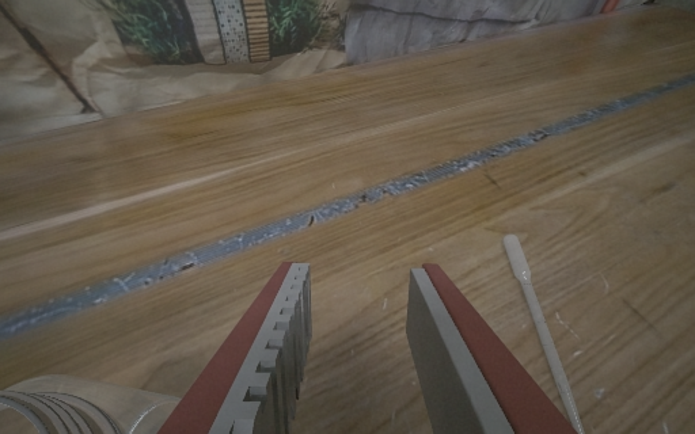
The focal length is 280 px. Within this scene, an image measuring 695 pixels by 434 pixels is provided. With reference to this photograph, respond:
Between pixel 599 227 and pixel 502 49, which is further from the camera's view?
pixel 502 49

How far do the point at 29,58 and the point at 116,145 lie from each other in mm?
107

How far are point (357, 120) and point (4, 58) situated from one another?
0.376 meters

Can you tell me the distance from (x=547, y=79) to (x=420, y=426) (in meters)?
0.509

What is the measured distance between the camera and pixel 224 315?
0.700 feet

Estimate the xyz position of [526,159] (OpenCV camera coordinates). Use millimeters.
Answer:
(206, -66, 322)

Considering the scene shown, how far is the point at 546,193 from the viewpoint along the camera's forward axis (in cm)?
29.0

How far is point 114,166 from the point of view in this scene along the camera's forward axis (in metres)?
0.315

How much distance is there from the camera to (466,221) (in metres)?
0.268

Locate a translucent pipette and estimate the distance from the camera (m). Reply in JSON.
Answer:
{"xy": [513, 243], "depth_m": 0.238}

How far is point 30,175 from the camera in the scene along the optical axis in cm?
30.6

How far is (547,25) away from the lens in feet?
1.879

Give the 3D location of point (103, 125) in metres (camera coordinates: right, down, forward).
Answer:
(-0.316, -0.119, 0.362)

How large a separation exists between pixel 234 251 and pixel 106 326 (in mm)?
102

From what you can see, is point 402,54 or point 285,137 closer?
point 285,137

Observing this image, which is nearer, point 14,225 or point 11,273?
point 11,273

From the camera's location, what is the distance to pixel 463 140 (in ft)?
1.126

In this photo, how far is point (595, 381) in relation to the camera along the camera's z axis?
187 mm
